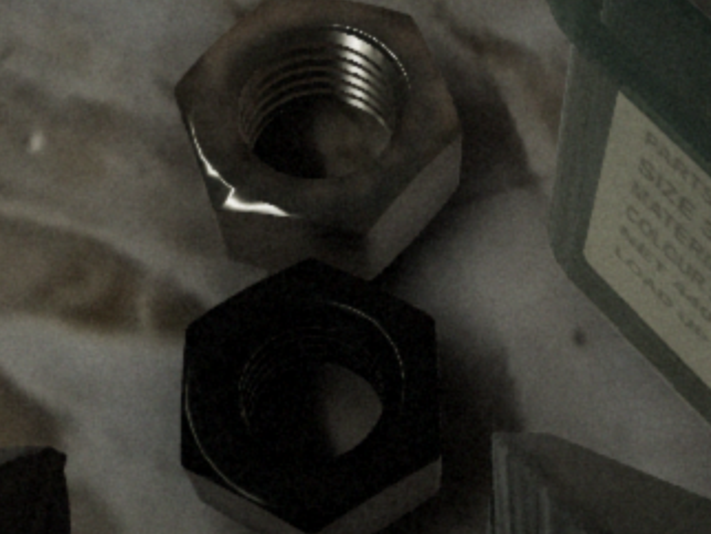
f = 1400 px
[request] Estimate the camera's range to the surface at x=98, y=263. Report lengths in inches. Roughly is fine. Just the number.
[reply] 5
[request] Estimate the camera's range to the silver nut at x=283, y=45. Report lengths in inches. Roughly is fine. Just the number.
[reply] 5
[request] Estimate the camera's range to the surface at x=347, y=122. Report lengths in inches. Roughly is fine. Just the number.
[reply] 5
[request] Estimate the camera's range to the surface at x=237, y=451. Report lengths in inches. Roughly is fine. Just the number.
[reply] 4
